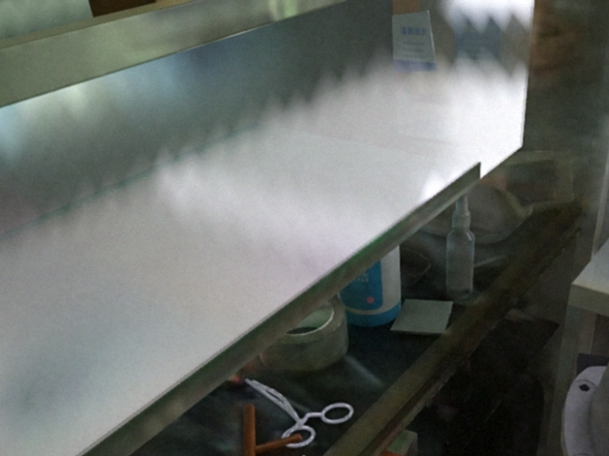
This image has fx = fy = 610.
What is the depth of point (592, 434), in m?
0.449
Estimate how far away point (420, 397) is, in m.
0.628
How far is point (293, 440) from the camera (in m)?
0.568
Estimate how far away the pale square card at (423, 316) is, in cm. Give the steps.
True size: about 6.0 cm
Edge pixels: (398, 315), (449, 318)
Size in the image = sqrt((449 - 398)^2 + (318 - 315)^2) = 51 px
Depth = focal length * true size / size in the image = 610 * 6.0 / 51 = 71.8 cm
